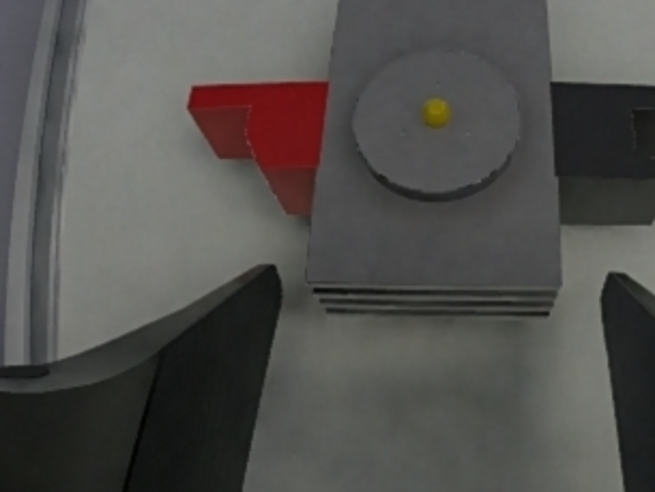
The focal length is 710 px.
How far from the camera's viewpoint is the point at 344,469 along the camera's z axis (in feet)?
0.587

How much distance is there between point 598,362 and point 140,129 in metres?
0.145

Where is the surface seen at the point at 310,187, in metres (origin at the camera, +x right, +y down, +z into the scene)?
(-0.004, -0.013, 0.163)

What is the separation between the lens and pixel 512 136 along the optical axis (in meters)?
0.142

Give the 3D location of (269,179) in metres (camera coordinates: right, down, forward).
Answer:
(-0.013, -0.015, 0.160)

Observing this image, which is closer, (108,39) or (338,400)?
(338,400)

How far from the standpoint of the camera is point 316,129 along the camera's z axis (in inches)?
6.16

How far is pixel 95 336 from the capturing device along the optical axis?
0.198 meters

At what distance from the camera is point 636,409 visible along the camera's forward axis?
11.7 cm

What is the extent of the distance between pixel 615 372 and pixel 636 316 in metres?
0.020

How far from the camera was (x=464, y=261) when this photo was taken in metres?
0.139

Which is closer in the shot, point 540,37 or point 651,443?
point 651,443

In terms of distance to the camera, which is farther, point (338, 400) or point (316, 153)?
point (338, 400)

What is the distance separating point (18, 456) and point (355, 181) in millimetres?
97

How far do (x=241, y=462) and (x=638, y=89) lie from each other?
0.392 feet

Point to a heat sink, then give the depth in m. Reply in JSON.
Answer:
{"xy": [471, 160], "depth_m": 0.142}

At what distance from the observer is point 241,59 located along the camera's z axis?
0.662 feet

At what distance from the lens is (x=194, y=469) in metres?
0.116
